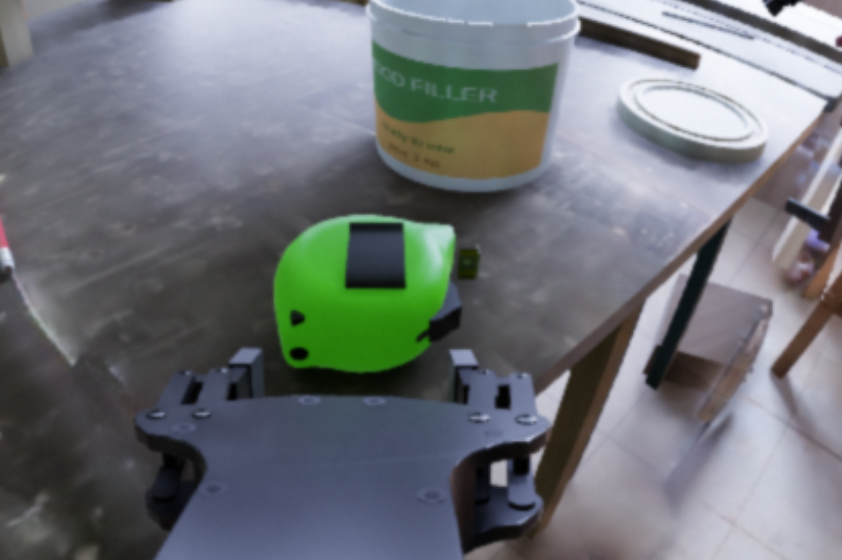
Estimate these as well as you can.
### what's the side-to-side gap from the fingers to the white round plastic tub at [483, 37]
right: 2.1 inches

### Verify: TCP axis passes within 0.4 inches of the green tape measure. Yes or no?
no

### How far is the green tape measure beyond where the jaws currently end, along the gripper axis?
approximately 0.2 inches

